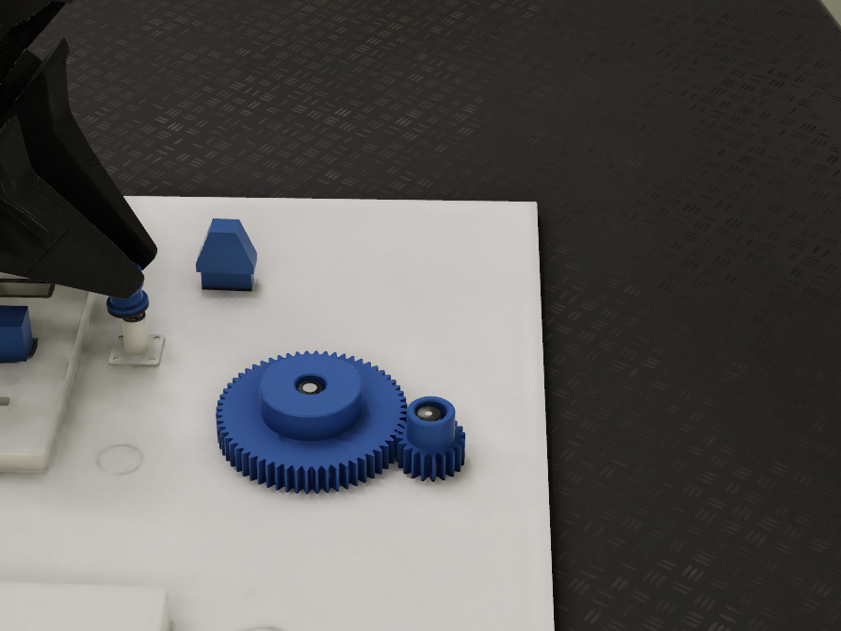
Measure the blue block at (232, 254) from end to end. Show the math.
Real span ≈ 2.1 cm
Opposite edges: (198, 253), (256, 255)
Span in the image = √((256 − 198)² + (255 − 253)²) = 58 px
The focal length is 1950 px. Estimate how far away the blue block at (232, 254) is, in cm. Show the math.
Depth = focal length × real span ÷ span in the image = 1950 × 2.1 ÷ 58 = 70.6 cm
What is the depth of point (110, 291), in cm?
65.2
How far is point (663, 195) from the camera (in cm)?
75.8
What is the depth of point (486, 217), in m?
0.739
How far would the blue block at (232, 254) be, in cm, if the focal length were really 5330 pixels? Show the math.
Depth = focal length × real span ÷ span in the image = 5330 × 2.1 ÷ 58 = 193.0 cm
